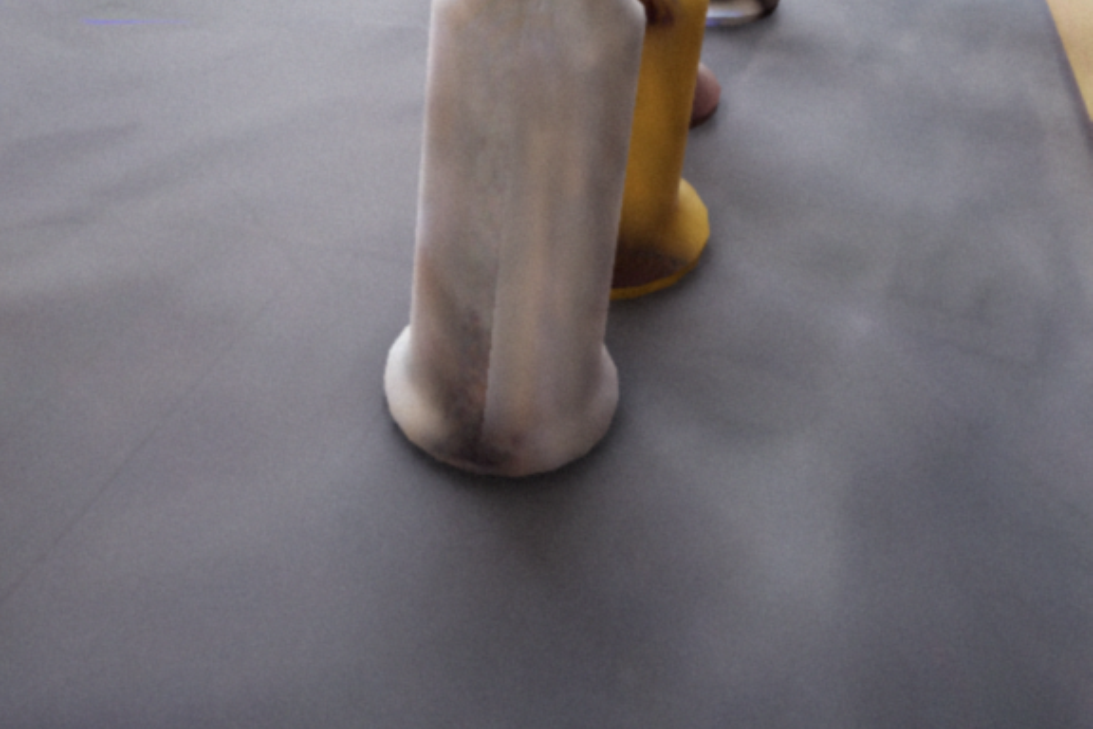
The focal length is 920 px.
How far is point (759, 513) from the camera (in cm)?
21.2
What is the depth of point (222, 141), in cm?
32.2
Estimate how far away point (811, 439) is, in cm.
23.1
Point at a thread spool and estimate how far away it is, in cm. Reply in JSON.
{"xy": [524, 63], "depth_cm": 15.7}
